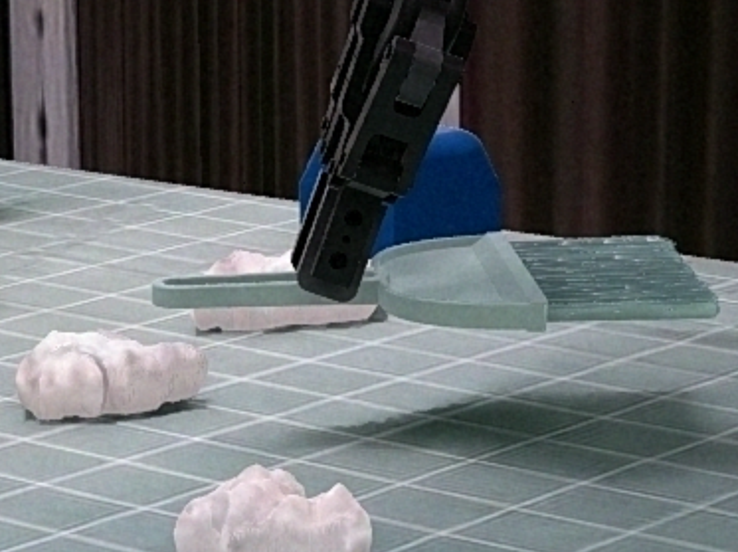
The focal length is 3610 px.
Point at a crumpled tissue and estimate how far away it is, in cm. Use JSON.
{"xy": [250, 515], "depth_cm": 112.2}
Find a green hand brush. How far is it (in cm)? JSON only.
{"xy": [547, 276], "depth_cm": 128.6}
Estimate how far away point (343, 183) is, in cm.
125.3
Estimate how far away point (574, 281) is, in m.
1.27
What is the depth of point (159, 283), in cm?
127.4
